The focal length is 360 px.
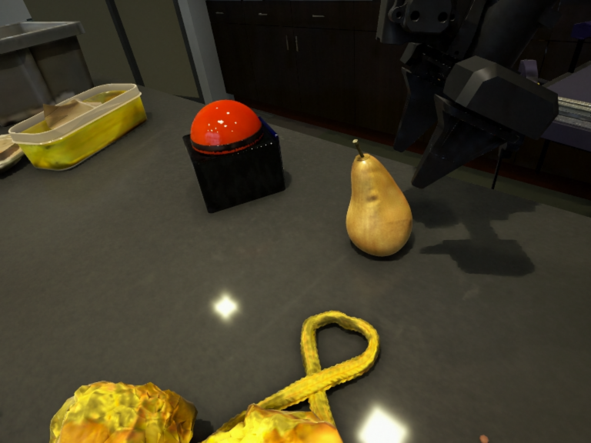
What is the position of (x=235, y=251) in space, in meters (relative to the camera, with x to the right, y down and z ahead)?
(-0.065, 0.033, 0.398)

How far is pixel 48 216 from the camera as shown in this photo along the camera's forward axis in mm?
500

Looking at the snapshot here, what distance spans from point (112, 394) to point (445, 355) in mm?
229

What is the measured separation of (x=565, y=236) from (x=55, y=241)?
575mm

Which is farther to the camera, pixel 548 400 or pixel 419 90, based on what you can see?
pixel 419 90

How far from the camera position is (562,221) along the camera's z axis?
0.379 metres

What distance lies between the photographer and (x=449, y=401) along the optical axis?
0.821ft

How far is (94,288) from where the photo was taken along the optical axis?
0.378 metres

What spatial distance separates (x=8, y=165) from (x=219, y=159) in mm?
454

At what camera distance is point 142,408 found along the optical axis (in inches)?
8.16

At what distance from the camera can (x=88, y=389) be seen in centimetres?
20.9

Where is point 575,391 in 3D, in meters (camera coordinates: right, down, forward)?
(0.190, 0.115, 0.246)

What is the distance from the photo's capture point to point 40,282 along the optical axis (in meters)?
0.394

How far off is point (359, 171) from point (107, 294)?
27.9 cm

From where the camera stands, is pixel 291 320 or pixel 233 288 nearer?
pixel 291 320

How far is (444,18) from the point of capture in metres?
0.242

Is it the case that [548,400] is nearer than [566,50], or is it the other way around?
[548,400]
